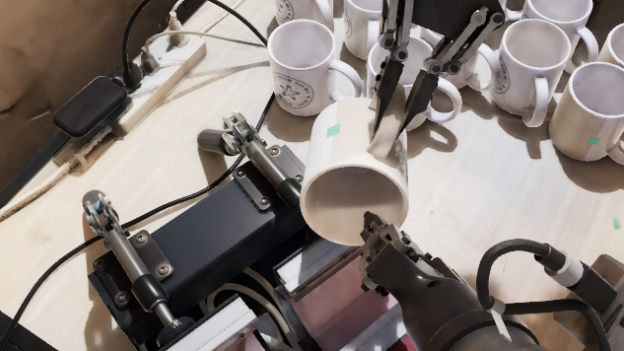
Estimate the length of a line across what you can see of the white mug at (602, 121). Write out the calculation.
Real span: about 12.0 cm
Edges: (598, 158), (609, 63)
Span in the image = sqrt((609 - 598)^2 + (158 - 63)^2) = 96 px
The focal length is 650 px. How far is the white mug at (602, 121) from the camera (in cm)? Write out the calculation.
Distance = focal length * real span / span in the image = 650 * 12.0 / 96 = 81.2 cm
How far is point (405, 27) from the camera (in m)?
0.453
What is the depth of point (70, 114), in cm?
79.6
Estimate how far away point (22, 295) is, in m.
0.733
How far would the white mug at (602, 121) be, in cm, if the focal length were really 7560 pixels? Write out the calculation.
Distance = focal length * real span / span in the image = 7560 * 12.0 / 96 = 945.0 cm
